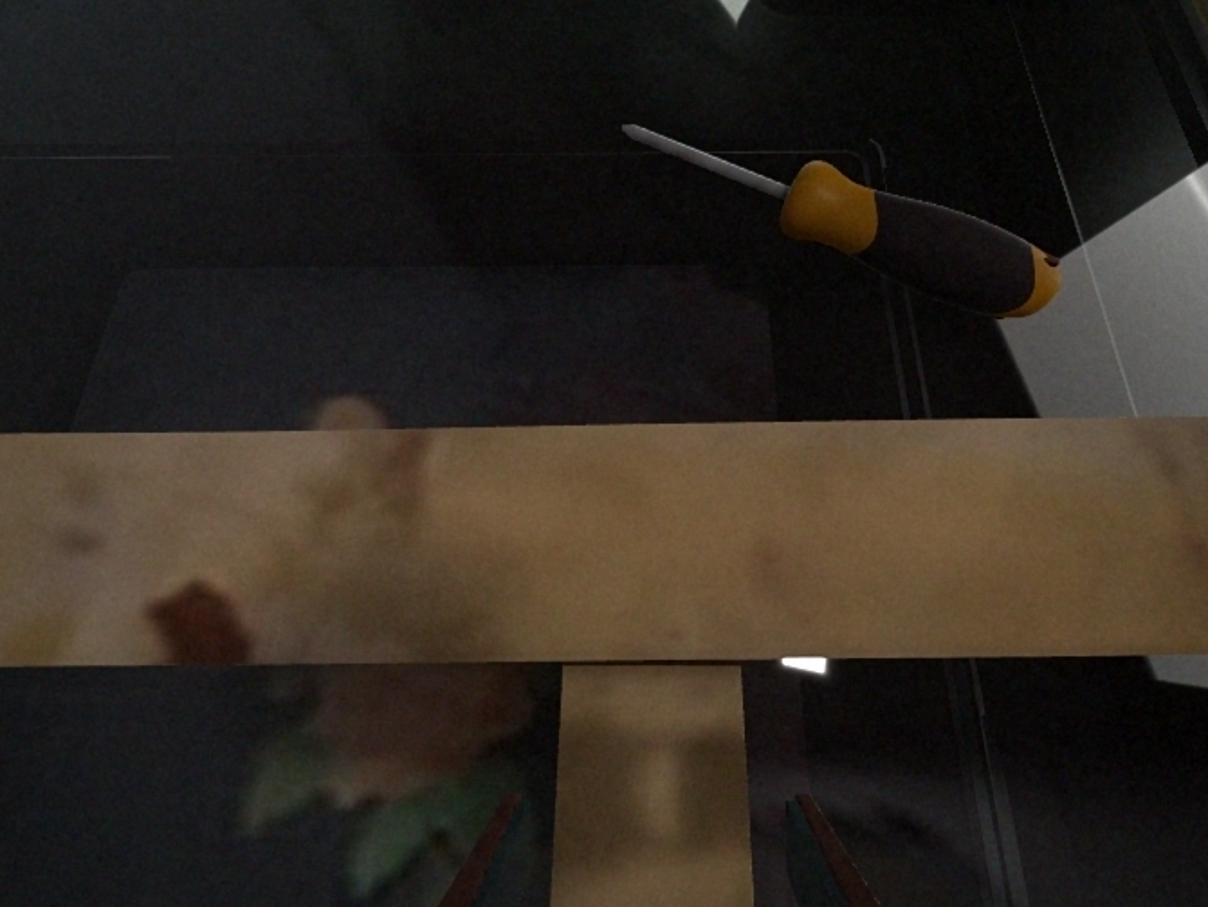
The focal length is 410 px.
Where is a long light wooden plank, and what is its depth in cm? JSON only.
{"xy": [80, 592], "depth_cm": 13.4}
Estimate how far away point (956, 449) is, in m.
0.145
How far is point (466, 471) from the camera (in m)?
0.143
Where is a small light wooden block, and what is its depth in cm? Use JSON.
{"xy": [662, 788], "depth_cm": 12.9}
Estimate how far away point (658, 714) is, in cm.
13.4
